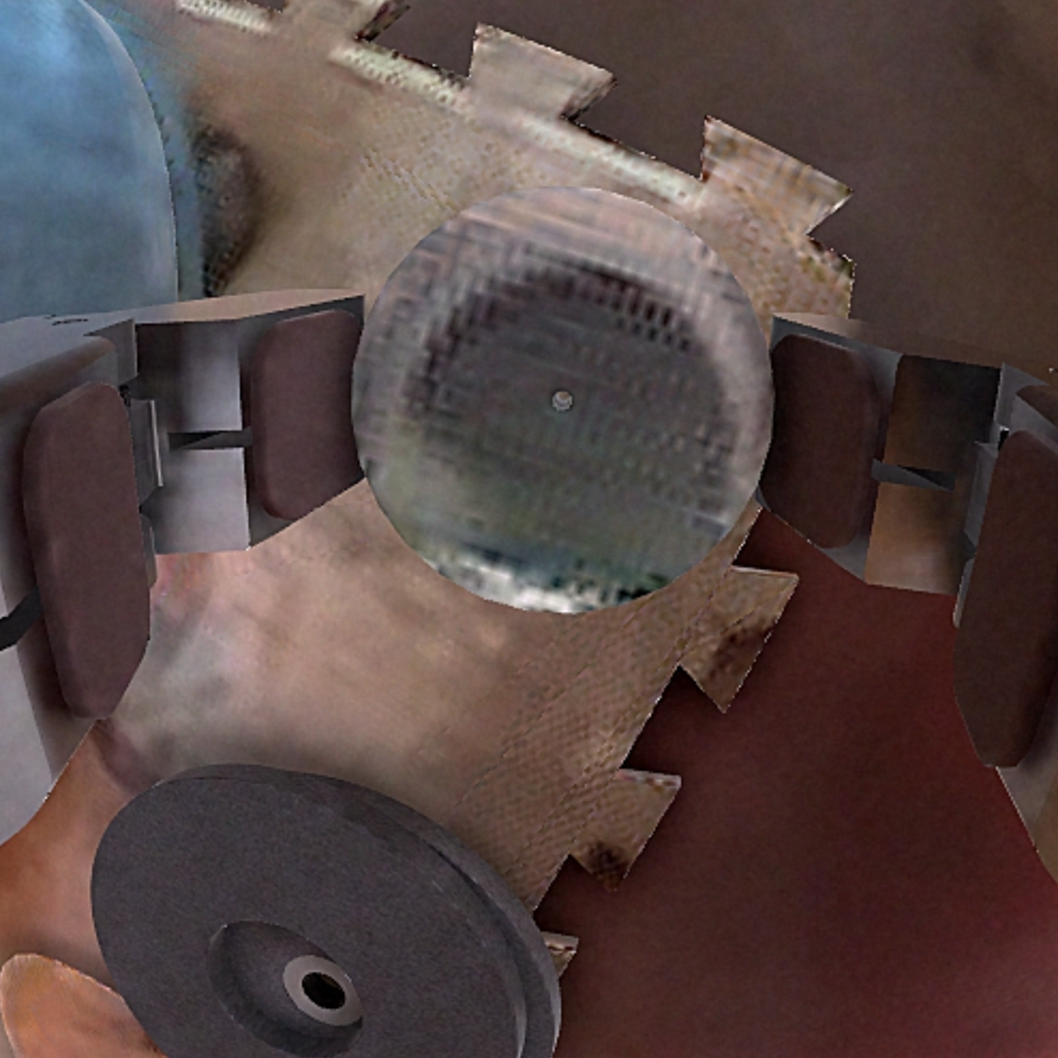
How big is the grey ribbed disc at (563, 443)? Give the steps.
Real size ≈ 6.7 cm
Edge pixels: (563, 186), (563, 612)
Size in pixels = 612 − 186 = 426 px
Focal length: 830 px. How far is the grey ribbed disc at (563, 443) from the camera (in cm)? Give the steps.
Depth = focal length × real size ÷ size in pixels = 830 × 6.7 ÷ 426 = 13.1 cm
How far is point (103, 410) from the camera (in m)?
0.07
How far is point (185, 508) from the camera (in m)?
0.11
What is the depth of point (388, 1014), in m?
0.20
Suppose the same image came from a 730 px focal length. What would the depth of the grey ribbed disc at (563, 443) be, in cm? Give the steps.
Depth = focal length × real size ÷ size in pixels = 730 × 6.7 ÷ 426 = 11.5 cm
